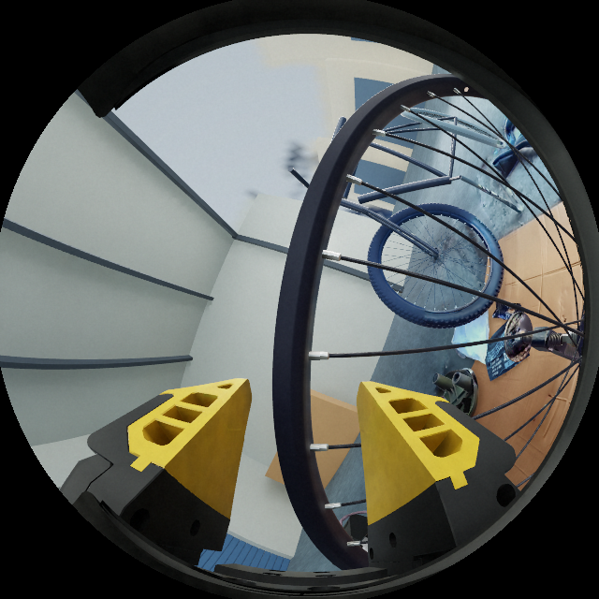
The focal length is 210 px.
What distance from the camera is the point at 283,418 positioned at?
0.262 feet

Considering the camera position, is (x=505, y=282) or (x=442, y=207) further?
(x=442, y=207)

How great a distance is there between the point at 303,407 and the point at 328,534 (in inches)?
3.58

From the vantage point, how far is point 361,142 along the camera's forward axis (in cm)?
9.7

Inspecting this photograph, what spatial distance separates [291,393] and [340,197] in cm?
9.9

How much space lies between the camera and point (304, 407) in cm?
8.5

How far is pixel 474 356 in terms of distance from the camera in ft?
2.225

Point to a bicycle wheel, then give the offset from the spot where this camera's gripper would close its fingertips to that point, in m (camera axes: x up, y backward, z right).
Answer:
[424, 318], offset (-0.034, -0.634, 0.484)

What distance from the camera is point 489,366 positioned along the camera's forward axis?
21.79 inches

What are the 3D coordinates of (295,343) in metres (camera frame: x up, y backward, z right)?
(-0.018, -0.084, -0.002)

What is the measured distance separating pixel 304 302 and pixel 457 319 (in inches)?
32.37

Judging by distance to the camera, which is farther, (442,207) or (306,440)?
(442,207)

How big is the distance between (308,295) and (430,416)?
0.215 feet

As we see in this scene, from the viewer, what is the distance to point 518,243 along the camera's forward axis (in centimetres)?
51.1

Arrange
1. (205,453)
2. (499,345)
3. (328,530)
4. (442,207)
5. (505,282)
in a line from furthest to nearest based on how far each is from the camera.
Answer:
(442,207) → (505,282) → (499,345) → (328,530) → (205,453)

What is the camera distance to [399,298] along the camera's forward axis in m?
0.823

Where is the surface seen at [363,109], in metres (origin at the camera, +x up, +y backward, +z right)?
(0.121, -0.091, 0.041)

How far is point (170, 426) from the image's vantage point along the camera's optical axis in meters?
0.044
